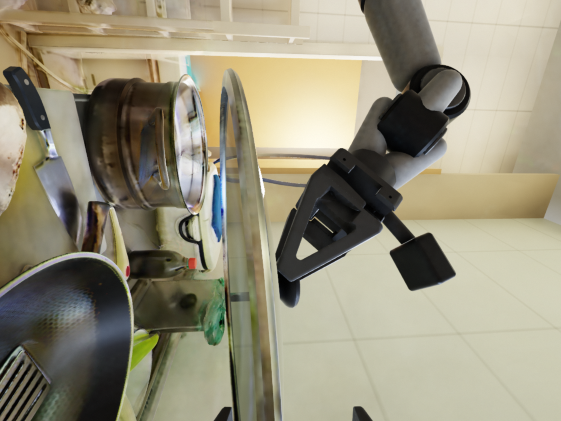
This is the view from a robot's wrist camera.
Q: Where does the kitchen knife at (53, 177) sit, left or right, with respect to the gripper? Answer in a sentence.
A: To center on the kitchen knife, the arm must translate left.
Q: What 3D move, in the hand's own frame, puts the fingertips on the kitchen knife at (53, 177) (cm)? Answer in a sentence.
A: Move the gripper 32.6 centimetres left, 5.0 centimetres up and 30.1 centimetres forward.
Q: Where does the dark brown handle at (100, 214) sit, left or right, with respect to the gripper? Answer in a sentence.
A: To center on the dark brown handle, the arm must translate left.
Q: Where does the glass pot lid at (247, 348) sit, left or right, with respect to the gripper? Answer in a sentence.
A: To center on the glass pot lid at (247, 348), the arm must translate left.
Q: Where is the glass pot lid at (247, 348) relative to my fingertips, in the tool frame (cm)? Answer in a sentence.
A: It's 4.1 centimetres left, 9.5 centimetres down and 14.7 centimetres forward in the gripper's frame.
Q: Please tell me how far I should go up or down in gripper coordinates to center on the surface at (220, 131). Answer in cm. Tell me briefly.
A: You'd move 10.7 centimetres up.
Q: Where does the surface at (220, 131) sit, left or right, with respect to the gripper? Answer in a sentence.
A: To center on the surface at (220, 131), the arm must translate left.
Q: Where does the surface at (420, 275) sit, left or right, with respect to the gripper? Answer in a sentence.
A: To center on the surface at (420, 275), the arm must translate right.
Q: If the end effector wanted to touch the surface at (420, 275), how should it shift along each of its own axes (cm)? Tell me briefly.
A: You'd move 11.3 centimetres right, 1.4 centimetres down and 13.9 centimetres forward.
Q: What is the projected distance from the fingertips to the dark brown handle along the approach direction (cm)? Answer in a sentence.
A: The dark brown handle lies ahead of the gripper tips, along the gripper axis, by 33.5 centimetres.
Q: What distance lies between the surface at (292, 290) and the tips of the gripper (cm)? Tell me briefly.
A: The surface at (292, 290) sits 9.7 centimetres from the gripper's fingertips.
